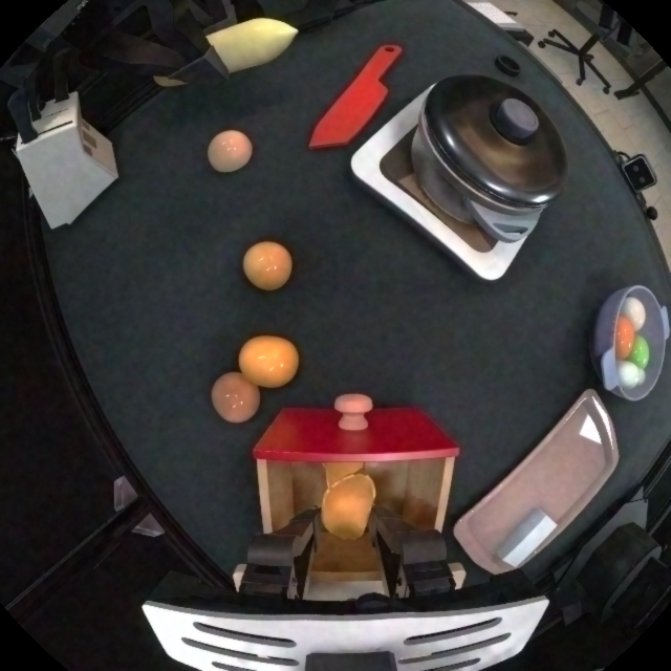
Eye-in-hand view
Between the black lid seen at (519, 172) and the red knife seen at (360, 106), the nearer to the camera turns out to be the black lid.
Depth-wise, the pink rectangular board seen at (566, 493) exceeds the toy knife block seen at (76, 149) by eight centimetres.
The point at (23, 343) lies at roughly nineteen centimetres from the camera.
